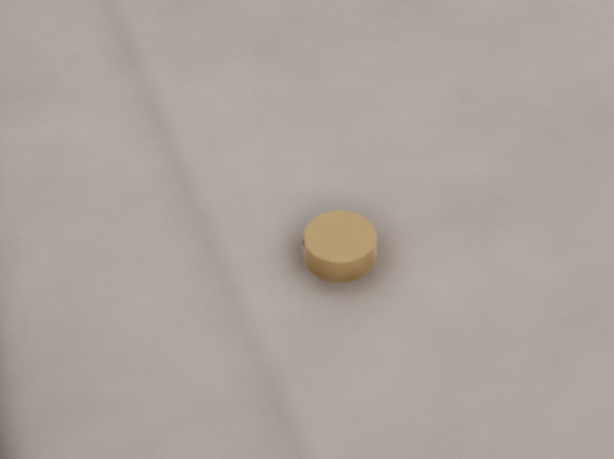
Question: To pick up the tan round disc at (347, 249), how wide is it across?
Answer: about 0.020 m

